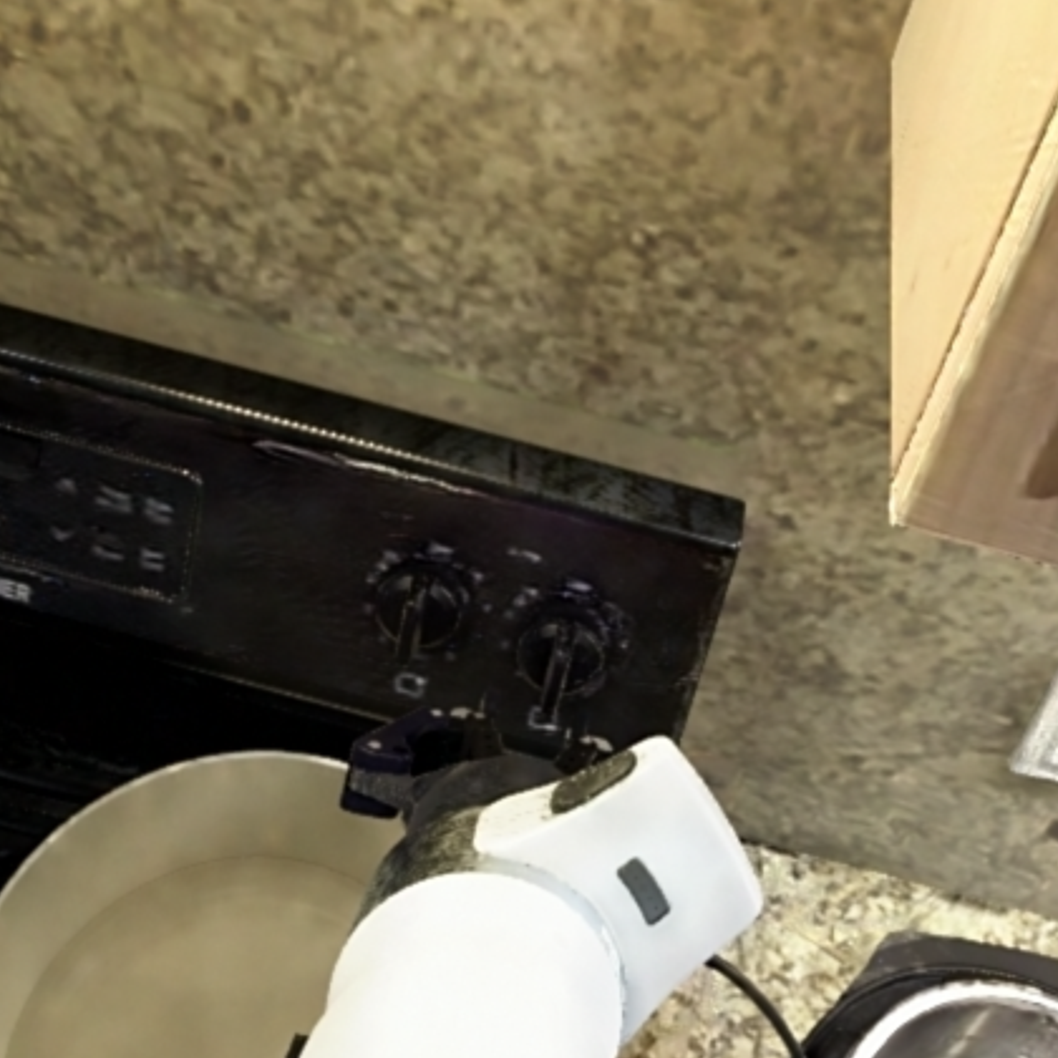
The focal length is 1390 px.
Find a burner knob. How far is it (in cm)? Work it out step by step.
Location: (557, 651)
Edges: (526, 678), (599, 641)
Apparent size = √((599 − 526)² + (678 − 641)²) = 82 px
Actual size ≈ 4.2 cm
Depth = focal length × actual size / apparent size = 1390 × 4.2 / 82 = 71.2 cm
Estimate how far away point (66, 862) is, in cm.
69.8
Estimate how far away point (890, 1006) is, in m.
0.70
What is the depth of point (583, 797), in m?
0.44
